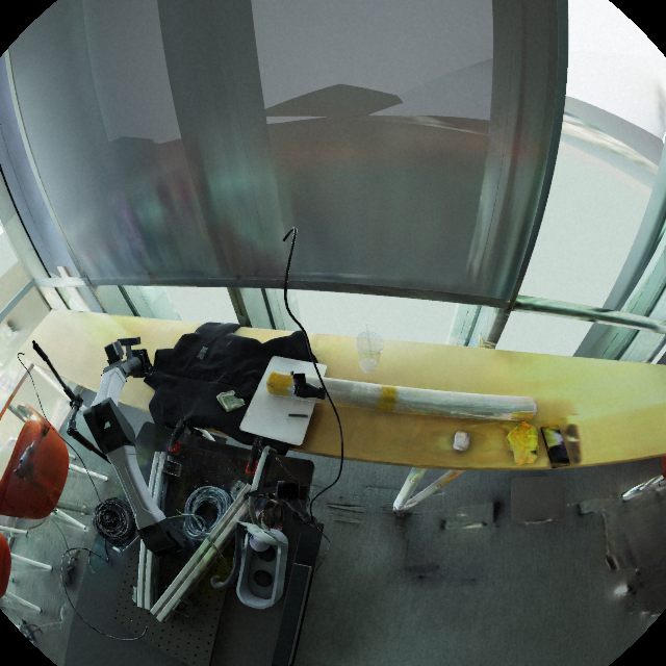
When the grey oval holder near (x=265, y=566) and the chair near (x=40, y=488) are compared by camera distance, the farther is the chair.
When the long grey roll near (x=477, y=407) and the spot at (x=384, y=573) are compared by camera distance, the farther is the spot at (x=384, y=573).
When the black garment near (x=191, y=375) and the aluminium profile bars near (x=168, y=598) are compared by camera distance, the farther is the black garment.
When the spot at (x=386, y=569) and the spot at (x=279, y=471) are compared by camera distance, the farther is the spot at (x=386, y=569).
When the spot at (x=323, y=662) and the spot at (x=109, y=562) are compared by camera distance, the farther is the spot at (x=323, y=662).
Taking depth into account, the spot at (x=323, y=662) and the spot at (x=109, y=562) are 99.0 cm apart.
